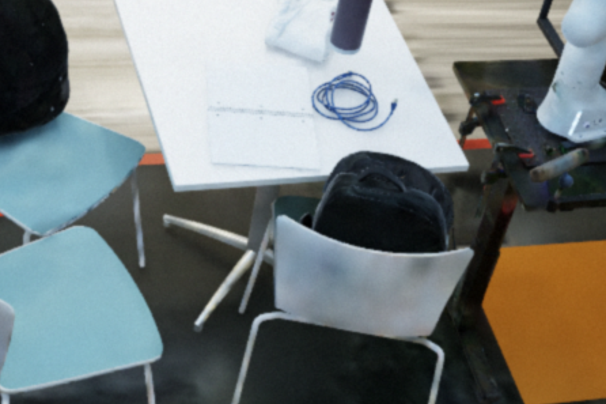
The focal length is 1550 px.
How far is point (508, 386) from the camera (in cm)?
434.4
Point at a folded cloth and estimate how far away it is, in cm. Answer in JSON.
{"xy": [292, 27], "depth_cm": 410.7}
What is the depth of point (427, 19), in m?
5.63
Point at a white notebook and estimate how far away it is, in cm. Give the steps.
Location: (280, 108)
Opposite edges: (207, 114), (313, 114)
Size in the image = 313 - 207 = 106 px
Real size ≈ 27.3 cm
Depth = focal length · real size / size in the image = 1550 · 27.3 / 106 = 399.2 cm
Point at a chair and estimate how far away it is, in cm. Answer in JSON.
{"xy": [105, 325], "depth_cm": 364.6}
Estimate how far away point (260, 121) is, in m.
3.87
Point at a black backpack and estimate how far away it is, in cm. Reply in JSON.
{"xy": [0, 97], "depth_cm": 396.7}
